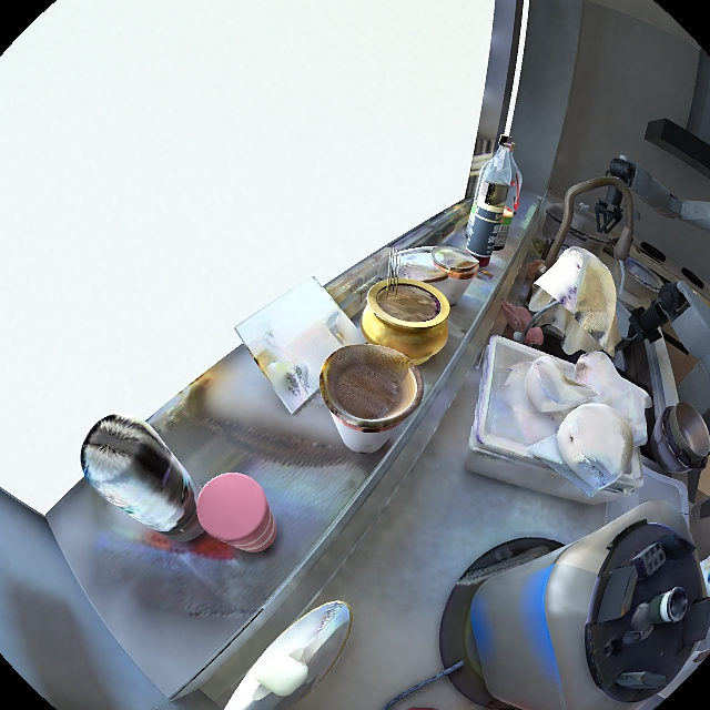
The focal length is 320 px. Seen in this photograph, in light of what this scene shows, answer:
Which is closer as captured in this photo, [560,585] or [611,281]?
[560,585]

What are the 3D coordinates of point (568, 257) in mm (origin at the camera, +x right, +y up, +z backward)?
(336, 153, -409)

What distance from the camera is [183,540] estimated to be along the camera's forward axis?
227 millimetres

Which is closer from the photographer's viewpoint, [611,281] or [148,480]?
[148,480]

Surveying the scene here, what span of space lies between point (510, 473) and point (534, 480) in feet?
0.13

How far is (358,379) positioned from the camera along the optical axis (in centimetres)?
28.1

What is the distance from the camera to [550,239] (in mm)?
821

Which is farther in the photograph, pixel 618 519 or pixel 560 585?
pixel 618 519

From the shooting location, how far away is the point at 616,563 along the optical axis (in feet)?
0.47

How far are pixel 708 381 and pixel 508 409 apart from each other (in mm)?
969

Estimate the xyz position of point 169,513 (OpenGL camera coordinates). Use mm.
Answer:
(-136, -116, -187)

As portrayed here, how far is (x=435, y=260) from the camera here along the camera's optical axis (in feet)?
1.46

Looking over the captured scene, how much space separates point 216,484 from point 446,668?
1.106ft

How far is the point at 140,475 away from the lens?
0.15m

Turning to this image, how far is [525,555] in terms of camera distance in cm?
32.5

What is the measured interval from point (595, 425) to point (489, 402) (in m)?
0.14

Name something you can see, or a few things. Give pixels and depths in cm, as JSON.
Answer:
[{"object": "rounded cylindrical jar", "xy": [113, 449], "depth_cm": 15.4}, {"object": "cream hanging cloth", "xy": [569, 283], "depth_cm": 40.7}, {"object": "pink cylindrical container", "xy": [246, 523], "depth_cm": 18.9}, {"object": "card", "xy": [312, 333], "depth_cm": 38.4}]

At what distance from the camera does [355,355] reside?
0.29 m
